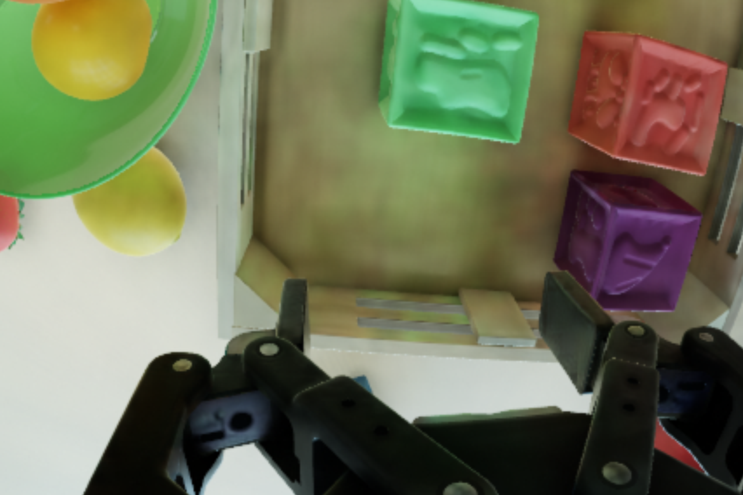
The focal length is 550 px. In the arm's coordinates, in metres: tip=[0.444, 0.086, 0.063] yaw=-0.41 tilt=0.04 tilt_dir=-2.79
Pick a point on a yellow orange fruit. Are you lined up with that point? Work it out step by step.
Yellow orange fruit: at (74, 56)
Spot straight below the gripper: (394, 189)
Gap right in the image ≈ -0.134 m
Gap up in the image ≈ 0.080 m
Image right, in the arm's axes = (cos(yaw), sin(yaw)) = (cos(-0.41), sin(-0.41)) = (0.917, -0.399)
Image up, in the arm's axes = (-sin(yaw), cos(yaw)) = (0.399, 0.917)
Move = gap right * image right + gap up * image up = -0.134 * (0.917, -0.399) + 0.080 * (0.399, 0.917) = (-0.091, 0.127) m
Goal = tip + move = (0.444, 0.086) + (-0.091, 0.127) = (0.353, 0.213) m
Distance to move = sqrt((-0.091)^2 + 0.127^2) = 0.156 m
Lined up (within 0.02 m)? 0.156 >= 0.02, so no
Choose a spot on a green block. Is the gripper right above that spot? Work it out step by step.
Green block: at (424, 58)
Spot straight below the gripper: (394, 189)
Gap right in the image ≈ 0.007 m
Gap up in the image ≈ 0.069 m
Image right, in the arm's axes = (cos(yaw), sin(yaw)) = (cos(-0.41), sin(-0.41)) = (0.917, -0.399)
Image up, in the arm's axes = (-sin(yaw), cos(yaw)) = (0.399, 0.917)
Move = gap right * image right + gap up * image up = 0.007 * (0.917, -0.399) + 0.069 * (0.399, 0.917) = (0.034, 0.060) m
Goal = tip + move = (0.444, 0.086) + (0.034, 0.060) = (0.478, 0.146) m
Distance to move = sqrt(0.034^2 + 0.060^2) = 0.069 m
Lined up (within 0.02 m)? 0.069 >= 0.02, so no
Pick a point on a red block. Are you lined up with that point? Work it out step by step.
Red block: at (656, 93)
Spot straight below the gripper: (394, 189)
Gap right in the image ≈ 0.112 m
Gap up in the image ≈ 0.059 m
Image right, in the arm's axes = (cos(yaw), sin(yaw)) = (cos(-0.41), sin(-0.41)) = (0.917, -0.399)
Image up, in the arm's axes = (-sin(yaw), cos(yaw)) = (0.399, 0.917)
Move = gap right * image right + gap up * image up = 0.112 * (0.917, -0.399) + 0.059 * (0.399, 0.917) = (0.126, 0.009) m
Goal = tip + move = (0.444, 0.086) + (0.126, 0.009) = (0.570, 0.095) m
Distance to move = sqrt(0.126^2 + 0.009^2) = 0.126 m
Lined up (within 0.02 m)? 0.126 >= 0.02, so no
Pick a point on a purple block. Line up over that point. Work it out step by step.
Purple block: at (609, 253)
Spot straight below the gripper: (394, 189)
Gap right in the image ≈ 0.097 m
Gap up in the image ≈ -0.016 m
Image right, in the arm's axes = (cos(yaw), sin(yaw)) = (cos(-0.41), sin(-0.41)) = (0.917, -0.399)
Image up, in the arm's axes = (-sin(yaw), cos(yaw)) = (0.399, 0.917)
Move = gap right * image right + gap up * image up = 0.097 * (0.917, -0.399) + (-0.016) * (0.399, 0.917) = (0.083, -0.053) m
Goal = tip + move = (0.444, 0.086) + (0.083, -0.053) = (0.527, 0.033) m
Distance to move = sqrt(0.083^2 + (-0.053)^2) = 0.098 m
Already lined up (within 0.02 m)? 0.098 >= 0.02, so no
